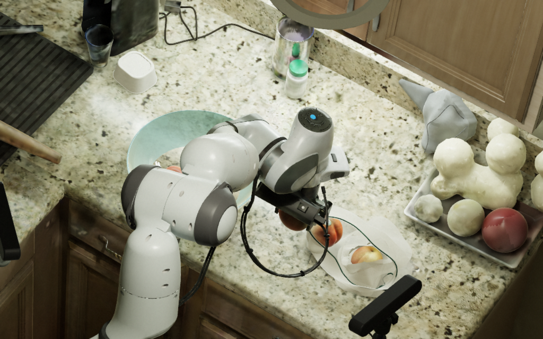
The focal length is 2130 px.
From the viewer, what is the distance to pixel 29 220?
14.814 ft

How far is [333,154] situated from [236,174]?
45.3 centimetres

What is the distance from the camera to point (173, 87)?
4.783 metres

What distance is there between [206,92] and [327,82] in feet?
0.920

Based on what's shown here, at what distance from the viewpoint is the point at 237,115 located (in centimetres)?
474.9

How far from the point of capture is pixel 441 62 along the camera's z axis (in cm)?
415.9

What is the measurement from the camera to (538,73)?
4049mm

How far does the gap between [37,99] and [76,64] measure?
0.136 metres

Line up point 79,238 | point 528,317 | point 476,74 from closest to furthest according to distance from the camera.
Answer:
1. point 476,74
2. point 79,238
3. point 528,317

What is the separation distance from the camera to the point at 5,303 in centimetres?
467.1

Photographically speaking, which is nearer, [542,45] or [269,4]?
[542,45]

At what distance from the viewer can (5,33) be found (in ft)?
15.748

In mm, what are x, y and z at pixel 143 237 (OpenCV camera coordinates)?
(-226, 119, 3751)

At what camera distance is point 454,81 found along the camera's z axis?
4164 millimetres

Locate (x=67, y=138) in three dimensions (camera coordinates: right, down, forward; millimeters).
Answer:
(-447, -68, 4663)

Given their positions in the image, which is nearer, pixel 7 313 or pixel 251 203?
pixel 251 203

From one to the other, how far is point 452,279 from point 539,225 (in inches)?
9.36
